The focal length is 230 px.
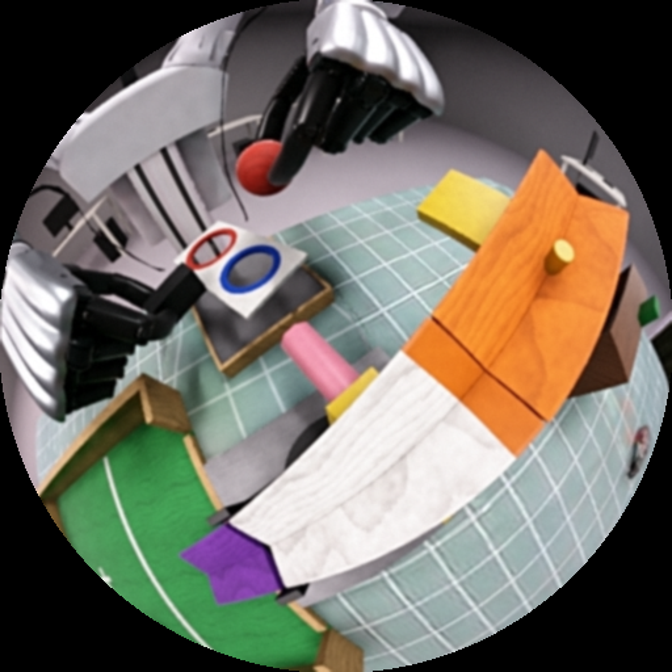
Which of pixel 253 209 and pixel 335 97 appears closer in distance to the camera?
pixel 335 97

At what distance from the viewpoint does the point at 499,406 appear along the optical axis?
0.061 m

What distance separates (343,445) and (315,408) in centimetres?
8.7

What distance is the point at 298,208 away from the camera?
1.609 metres

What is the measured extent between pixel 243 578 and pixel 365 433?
0.483 ft

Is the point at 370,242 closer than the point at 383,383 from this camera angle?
No

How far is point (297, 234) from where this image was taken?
0.280 metres

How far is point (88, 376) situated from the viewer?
0.250 ft

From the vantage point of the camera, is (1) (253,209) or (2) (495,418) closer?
(2) (495,418)

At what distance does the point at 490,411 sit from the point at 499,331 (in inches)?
1.09

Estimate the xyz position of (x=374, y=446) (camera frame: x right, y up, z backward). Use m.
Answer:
(0.014, -0.040, -0.078)

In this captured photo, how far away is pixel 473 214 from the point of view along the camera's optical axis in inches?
2.90

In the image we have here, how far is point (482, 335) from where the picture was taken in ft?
0.222

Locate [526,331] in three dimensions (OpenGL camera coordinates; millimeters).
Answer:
(68, 2, -63)

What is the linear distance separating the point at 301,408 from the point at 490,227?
0.159m

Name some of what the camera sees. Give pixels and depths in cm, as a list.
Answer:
- long angled board (553, 235): 5.9 cm
- white rectangular plate (253, 297): 14.7 cm
- pin (335, 382): 10.8 cm

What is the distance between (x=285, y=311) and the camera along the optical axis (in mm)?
204

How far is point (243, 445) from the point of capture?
15.2 cm
